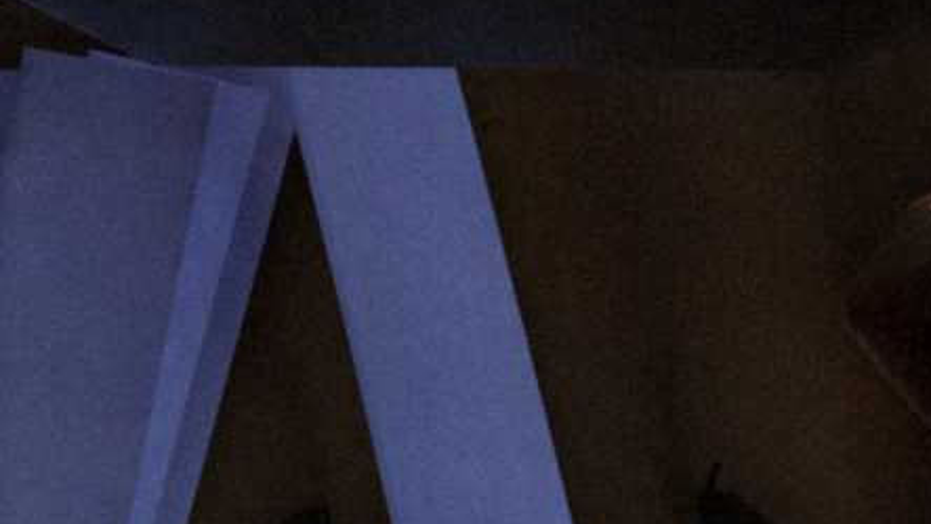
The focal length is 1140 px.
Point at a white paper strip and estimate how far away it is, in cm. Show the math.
Pixel: (471, 373)
Opposite edges: (350, 355), (518, 314)
Size in the image = sqrt((518 - 350)**2 + (355 - 314)**2) = 173 px
Actual size ~ 1.8 cm
Distance from the camera = focal length * actual size / size in the image = 1140 * 1.8 / 173 = 11.9 cm
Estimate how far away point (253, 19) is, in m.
0.02
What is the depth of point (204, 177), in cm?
12.1
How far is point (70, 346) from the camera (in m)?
0.12
